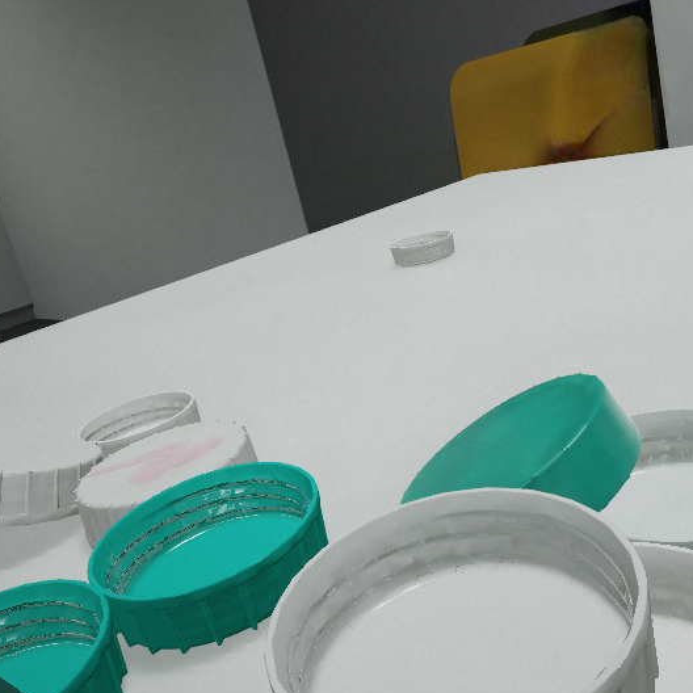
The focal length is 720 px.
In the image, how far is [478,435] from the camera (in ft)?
0.426

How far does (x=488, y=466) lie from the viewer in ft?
0.371

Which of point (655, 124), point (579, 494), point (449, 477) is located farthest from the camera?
point (655, 124)

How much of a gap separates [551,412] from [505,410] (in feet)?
0.057

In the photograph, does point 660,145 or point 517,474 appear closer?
point 517,474

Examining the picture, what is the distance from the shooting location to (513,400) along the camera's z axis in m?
0.134

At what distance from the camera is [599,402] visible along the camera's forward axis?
10.7cm

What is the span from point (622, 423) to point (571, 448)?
1.3cm

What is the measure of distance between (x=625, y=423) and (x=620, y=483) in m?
0.011

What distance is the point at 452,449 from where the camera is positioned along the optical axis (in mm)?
133

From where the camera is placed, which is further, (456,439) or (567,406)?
(456,439)

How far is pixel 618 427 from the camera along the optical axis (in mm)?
107

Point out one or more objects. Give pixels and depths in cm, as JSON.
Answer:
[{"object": "green cap", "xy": [163, 549], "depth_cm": 14.8}, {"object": "white cap", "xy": [507, 630], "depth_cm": 8.4}]

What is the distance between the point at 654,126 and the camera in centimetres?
132.0

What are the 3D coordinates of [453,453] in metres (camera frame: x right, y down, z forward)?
(0.019, 0.019, 0.130)

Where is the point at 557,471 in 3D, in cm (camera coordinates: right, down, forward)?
(2.9, 1.8, 10.0)

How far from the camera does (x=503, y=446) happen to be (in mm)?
116

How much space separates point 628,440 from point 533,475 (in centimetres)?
1.8
